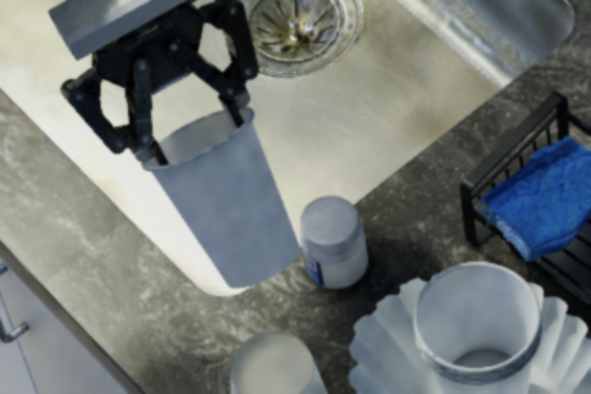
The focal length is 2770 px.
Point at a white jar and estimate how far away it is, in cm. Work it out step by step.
Position in the image: (342, 275)
Edges: (305, 264), (366, 254)
Apparent span = √((366 - 305)² + (264 - 254)²) = 62 px
Physical span ≈ 4.7 cm
Distance from the camera = focal length · physical span / apparent span = 2770 · 4.7 / 62 = 210.0 cm
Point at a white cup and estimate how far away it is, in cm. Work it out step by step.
Position in the image: (505, 327)
Edges: (412, 317), (540, 317)
Apparent span = 540 - 412 = 128 px
Physical span ≈ 8.9 cm
Distance from the camera = focal length · physical span / apparent span = 2770 · 8.9 / 128 = 192.6 cm
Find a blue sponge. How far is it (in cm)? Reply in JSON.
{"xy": [554, 187], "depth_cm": 206.0}
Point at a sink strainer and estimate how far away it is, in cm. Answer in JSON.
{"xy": [288, 38], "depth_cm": 247.2}
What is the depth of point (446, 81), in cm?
238.7
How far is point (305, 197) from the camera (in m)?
2.342
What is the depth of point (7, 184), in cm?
221.7
